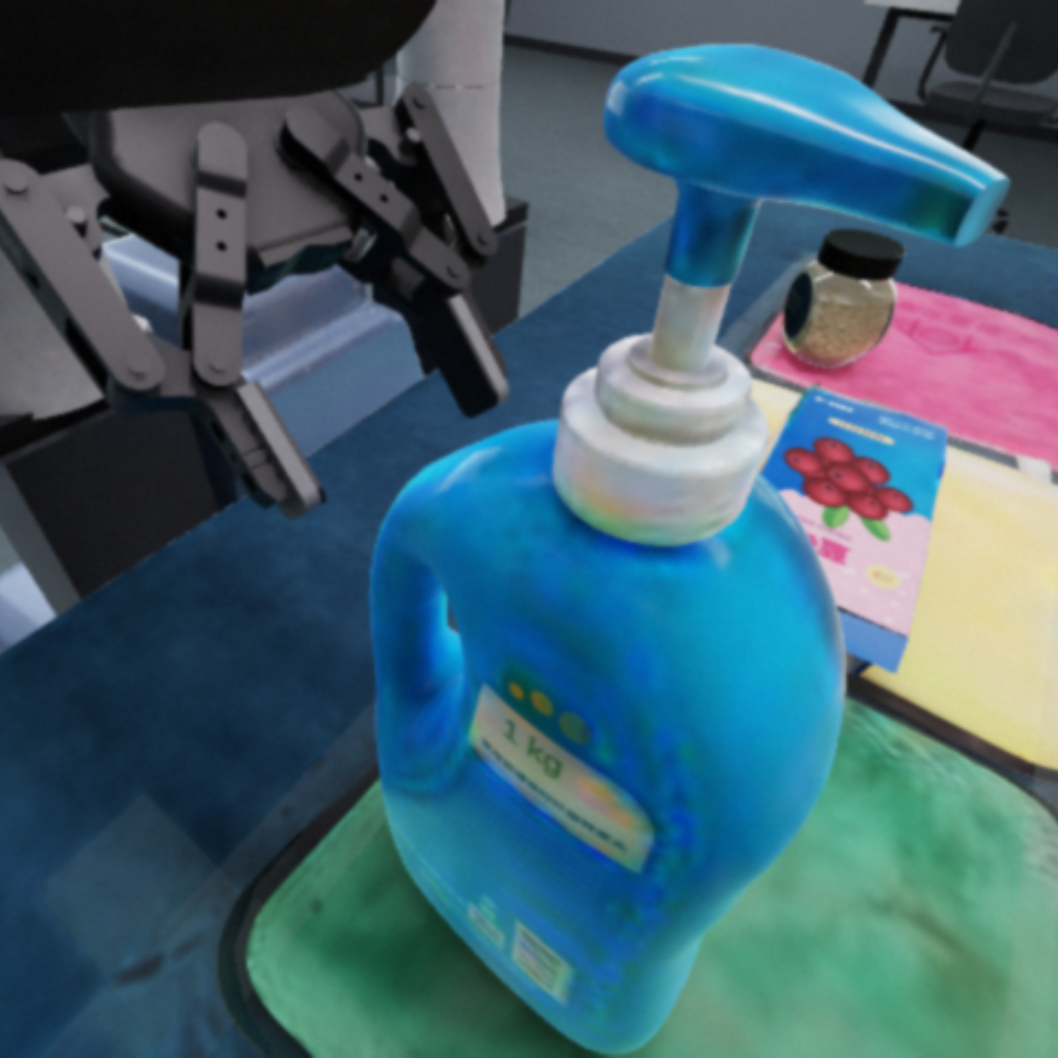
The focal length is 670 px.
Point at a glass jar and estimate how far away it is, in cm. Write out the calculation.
Location: (854, 325)
Edge pixels: (782, 304), (888, 329)
Size in the image = sqrt((888 - 782)**2 + (329 - 304)**2) = 109 px
True size ~ 9.4 cm
Depth = focal length * true size / size in the image = 670 * 9.4 / 109 = 57.8 cm
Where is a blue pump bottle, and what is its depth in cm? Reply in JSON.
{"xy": [609, 737], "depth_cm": 12.4}
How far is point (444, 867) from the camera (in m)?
0.226
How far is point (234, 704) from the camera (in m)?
0.344
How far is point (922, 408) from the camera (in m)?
0.575
